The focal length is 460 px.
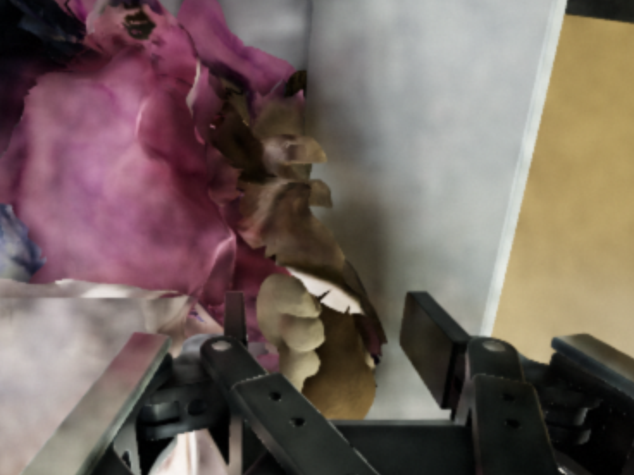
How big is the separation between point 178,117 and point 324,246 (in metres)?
0.113

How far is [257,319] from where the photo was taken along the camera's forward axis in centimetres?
19.7

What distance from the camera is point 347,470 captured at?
7.5cm

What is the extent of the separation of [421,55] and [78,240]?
153mm

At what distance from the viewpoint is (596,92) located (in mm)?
396

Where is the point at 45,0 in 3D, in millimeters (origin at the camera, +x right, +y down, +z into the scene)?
(-97, -85, 158)

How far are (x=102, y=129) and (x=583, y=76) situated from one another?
1.157 feet

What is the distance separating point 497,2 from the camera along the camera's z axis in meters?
0.175

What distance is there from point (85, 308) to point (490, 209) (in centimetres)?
14.2

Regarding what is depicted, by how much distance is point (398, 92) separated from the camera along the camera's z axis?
0.218 m

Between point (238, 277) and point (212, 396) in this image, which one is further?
point (238, 277)

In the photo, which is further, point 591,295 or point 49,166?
point 591,295

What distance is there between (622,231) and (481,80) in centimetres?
33.9

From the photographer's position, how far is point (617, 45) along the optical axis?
391 mm

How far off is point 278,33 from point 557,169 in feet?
0.806

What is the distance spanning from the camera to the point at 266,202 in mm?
177

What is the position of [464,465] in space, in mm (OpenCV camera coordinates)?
(26, 43, 89)

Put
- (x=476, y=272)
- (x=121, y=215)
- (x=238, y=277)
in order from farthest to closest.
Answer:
(x=238, y=277) > (x=476, y=272) > (x=121, y=215)

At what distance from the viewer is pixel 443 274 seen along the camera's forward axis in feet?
0.660

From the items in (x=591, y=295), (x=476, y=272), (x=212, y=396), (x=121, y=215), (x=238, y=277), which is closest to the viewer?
(x=212, y=396)

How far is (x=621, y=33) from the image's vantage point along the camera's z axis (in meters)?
0.389

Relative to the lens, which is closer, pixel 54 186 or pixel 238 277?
pixel 54 186

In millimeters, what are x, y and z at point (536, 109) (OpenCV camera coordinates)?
(66, -39, 167)
